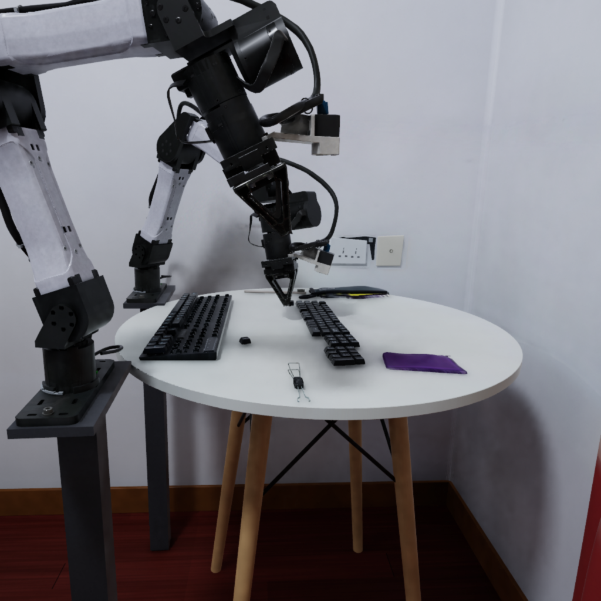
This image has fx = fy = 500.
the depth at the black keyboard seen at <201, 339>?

0.87 meters

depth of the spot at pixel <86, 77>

1.30 meters

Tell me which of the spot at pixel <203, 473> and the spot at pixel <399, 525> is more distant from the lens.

the spot at pixel <203, 473>

